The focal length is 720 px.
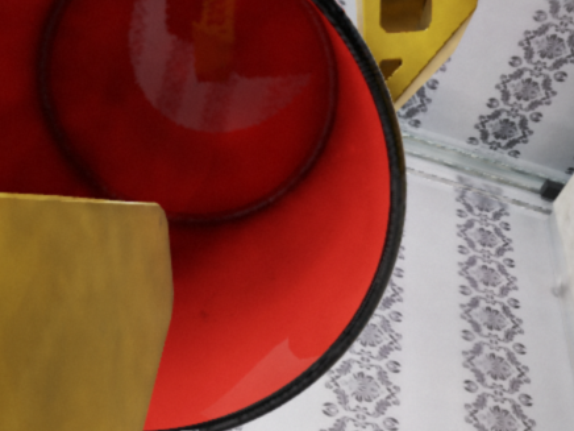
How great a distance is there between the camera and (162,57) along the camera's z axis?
17.6 cm

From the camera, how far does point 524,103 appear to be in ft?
2.738

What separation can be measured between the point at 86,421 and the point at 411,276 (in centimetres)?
71.5

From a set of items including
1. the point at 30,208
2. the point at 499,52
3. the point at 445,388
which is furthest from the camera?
the point at 499,52

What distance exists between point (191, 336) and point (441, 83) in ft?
2.407

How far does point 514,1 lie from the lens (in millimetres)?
753

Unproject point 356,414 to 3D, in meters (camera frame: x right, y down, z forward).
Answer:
(0.060, 0.172, 0.631)

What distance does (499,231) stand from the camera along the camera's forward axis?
84.5 centimetres

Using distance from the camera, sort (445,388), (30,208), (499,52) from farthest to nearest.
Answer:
1. (499,52)
2. (445,388)
3. (30,208)

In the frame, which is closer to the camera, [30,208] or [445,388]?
[30,208]

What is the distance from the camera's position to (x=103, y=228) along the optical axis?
0.067 metres

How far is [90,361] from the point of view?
0.210ft

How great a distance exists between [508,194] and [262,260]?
744 millimetres

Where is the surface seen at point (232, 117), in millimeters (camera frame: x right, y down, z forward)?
(-14, -25, 182)

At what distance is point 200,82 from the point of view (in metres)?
0.178

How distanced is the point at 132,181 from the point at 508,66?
700 mm

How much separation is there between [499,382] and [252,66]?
1.933 ft

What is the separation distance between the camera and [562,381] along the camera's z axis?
708 mm

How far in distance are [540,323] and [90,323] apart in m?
0.756

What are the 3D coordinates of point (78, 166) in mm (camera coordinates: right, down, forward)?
(-54, -13, 189)

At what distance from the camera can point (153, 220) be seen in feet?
0.272
